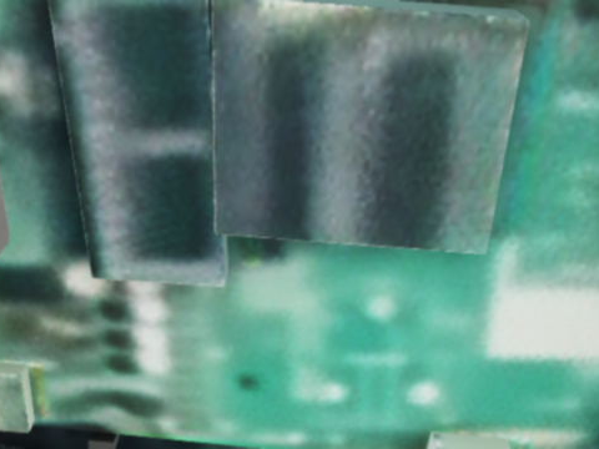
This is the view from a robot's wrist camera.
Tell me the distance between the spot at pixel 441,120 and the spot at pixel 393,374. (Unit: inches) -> 1.7 inches
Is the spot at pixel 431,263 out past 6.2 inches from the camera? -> no
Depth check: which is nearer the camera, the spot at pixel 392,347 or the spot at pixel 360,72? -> the spot at pixel 360,72
